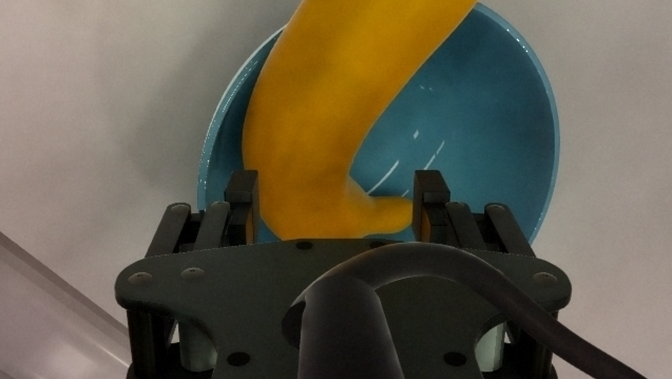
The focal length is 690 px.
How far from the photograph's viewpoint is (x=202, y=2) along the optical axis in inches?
11.40

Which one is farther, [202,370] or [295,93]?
[295,93]

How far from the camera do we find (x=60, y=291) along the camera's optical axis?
2.582ft

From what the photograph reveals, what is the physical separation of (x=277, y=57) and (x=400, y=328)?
0.385 feet

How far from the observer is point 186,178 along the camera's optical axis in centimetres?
31.4

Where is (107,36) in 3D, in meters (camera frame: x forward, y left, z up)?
(0.282, 0.094, 0.063)

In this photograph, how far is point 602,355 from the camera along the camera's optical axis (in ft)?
0.281

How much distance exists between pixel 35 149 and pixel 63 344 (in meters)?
0.576

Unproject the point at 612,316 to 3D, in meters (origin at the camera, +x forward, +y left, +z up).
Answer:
(0.435, -0.172, -0.079)

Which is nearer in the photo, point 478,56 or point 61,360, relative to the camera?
point 478,56

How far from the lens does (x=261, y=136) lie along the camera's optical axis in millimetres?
228

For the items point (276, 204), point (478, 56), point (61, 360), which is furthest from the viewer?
point (61, 360)

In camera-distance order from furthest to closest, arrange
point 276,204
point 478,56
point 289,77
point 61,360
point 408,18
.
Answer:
1. point 61,360
2. point 478,56
3. point 276,204
4. point 289,77
5. point 408,18

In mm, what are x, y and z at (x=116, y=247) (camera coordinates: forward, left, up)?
(315, 100, -27)

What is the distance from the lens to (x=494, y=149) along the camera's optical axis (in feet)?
1.020

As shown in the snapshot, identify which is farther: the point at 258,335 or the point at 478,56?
the point at 478,56

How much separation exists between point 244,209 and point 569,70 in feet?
0.786

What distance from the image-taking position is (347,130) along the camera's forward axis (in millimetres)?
216

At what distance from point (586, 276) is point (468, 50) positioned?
0.193 m

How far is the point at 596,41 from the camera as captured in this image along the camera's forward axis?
0.360 m

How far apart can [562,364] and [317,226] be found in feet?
0.809

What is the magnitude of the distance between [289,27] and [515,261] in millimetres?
106

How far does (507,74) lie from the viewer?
283mm
